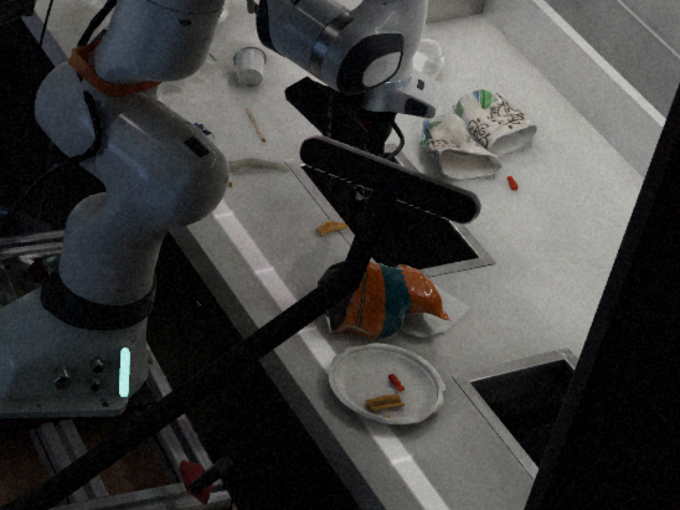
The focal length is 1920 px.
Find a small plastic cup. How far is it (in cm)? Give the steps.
Position in the image: (246, 70)
Edges: (250, 47), (250, 86)
Size in the image = 86 - 47 = 39 px
Actual size ~ 5.9 cm
Distance = focal length * actual size / size in the image = 1920 * 5.9 / 39 = 290.5 cm
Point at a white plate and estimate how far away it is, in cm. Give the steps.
Position in the image: (364, 380)
Edges: (330, 369), (442, 397)
Size in the image = sqrt((442 - 330)**2 + (397 - 369)**2) = 115 px
Actual size ~ 14.5 cm
Distance = focal length * actual size / size in the image = 1920 * 14.5 / 115 = 242.1 cm
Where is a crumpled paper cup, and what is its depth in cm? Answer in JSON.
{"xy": [447, 135], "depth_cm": 283.7}
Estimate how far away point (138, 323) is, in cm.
226.0
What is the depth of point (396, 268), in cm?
247.2
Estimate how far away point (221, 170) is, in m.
2.093
